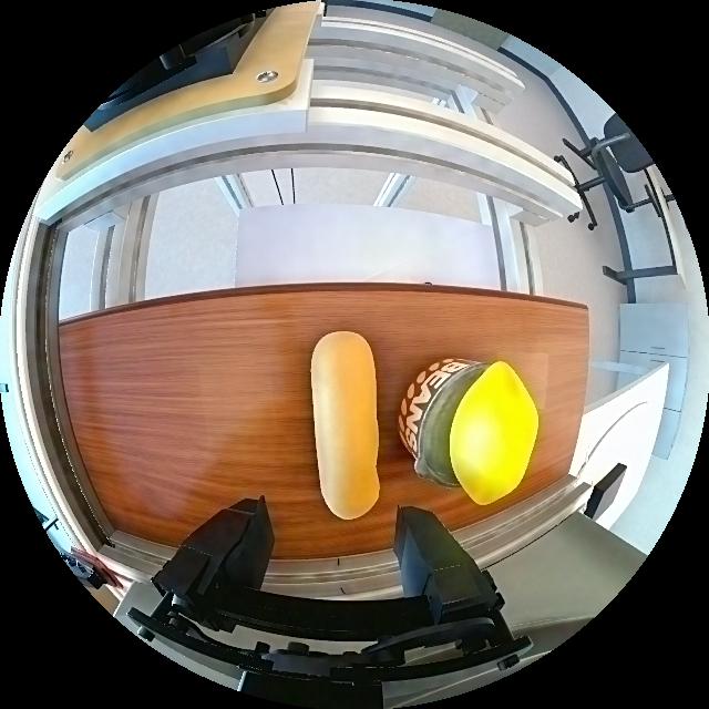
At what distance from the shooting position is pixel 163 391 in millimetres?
107

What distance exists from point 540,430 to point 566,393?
0.045 m

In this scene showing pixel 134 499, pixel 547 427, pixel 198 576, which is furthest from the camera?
pixel 547 427

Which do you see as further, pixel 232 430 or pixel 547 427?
pixel 547 427

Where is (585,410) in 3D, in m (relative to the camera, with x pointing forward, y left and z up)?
(0.271, -0.382, -0.093)

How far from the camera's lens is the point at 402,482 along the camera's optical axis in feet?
0.444

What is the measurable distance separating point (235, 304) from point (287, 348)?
0.116 ft

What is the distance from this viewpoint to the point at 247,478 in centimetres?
11.9

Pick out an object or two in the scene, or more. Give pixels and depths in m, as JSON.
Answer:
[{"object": "food can", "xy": [434, 377], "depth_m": 0.112}, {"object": "yellow lemon", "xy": [486, 470], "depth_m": 0.075}, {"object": "bread", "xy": [339, 401], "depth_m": 0.091}]

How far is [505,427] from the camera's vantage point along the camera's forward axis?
0.073m

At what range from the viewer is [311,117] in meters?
0.073

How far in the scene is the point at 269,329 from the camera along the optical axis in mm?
116

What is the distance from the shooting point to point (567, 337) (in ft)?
0.502

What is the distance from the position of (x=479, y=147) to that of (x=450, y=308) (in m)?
0.097

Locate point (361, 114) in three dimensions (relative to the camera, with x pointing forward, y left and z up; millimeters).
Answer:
(76, -3, 113)

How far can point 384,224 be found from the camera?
160 millimetres

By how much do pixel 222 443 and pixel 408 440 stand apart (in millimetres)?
100

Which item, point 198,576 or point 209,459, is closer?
point 198,576
